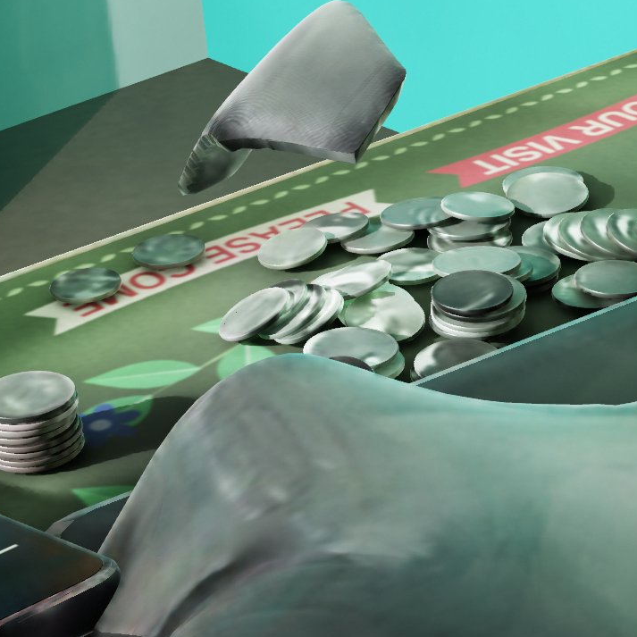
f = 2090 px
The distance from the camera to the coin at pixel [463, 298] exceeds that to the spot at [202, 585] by 8.0 in.
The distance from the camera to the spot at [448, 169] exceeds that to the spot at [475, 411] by 10.3 in.
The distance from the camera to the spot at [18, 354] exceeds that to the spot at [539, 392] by 4.1 in.
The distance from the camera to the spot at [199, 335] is 22.8 in.
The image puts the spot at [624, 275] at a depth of 22.8 in.
